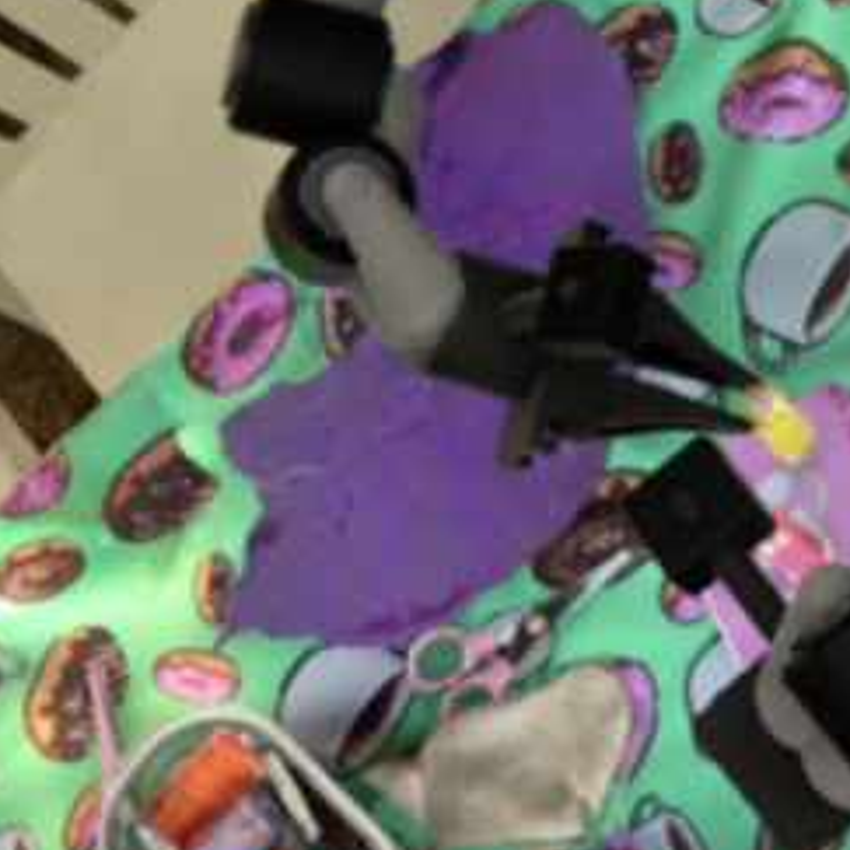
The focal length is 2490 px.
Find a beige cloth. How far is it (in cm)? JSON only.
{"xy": [487, 764], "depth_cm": 116.2}
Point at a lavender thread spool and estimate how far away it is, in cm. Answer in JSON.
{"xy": [253, 827], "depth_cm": 114.6}
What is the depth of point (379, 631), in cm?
120.9
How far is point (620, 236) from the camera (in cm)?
122.9
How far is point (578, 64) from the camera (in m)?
1.269
